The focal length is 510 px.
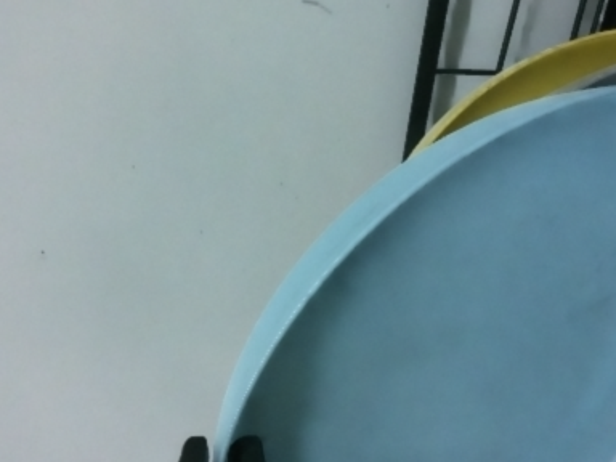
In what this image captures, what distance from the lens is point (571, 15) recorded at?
0.368 metres

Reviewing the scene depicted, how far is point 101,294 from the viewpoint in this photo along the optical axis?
13.75 inches

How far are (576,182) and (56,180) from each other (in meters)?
0.283

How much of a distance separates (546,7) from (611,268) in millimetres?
251

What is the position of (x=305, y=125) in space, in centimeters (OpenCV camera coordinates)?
(-0.4, -7.0, 34.3)

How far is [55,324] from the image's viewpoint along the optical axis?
34.8 cm

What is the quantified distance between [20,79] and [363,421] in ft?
0.877

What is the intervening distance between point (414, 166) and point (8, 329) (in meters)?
0.343

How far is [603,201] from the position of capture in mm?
159

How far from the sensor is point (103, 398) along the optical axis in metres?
0.386

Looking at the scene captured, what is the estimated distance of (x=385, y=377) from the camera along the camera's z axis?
0.149 meters

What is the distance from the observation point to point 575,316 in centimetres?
17.7

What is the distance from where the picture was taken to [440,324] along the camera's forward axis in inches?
5.91

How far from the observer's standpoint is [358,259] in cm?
12.7

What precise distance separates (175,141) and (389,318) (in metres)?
0.226

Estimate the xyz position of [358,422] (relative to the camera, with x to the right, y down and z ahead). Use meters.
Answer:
(0.013, 0.056, 0.153)

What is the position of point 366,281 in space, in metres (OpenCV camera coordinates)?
(0.014, 0.013, 0.131)

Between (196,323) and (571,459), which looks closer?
(571,459)
